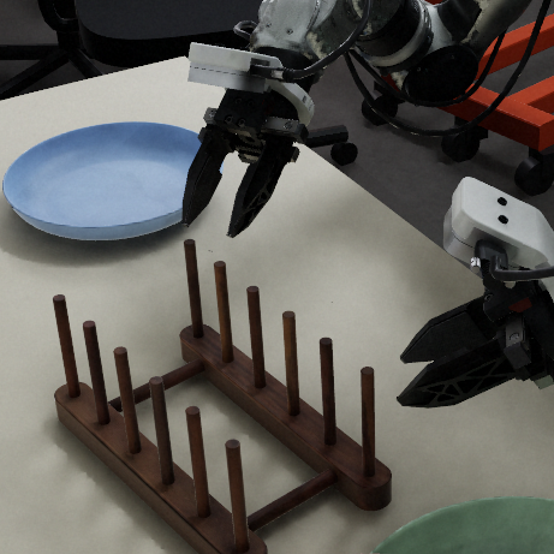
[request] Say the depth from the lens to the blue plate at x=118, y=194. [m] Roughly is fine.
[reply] 1.11 metres
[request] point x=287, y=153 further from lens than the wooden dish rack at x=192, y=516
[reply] yes
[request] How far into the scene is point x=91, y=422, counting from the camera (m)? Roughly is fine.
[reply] 0.83 metres
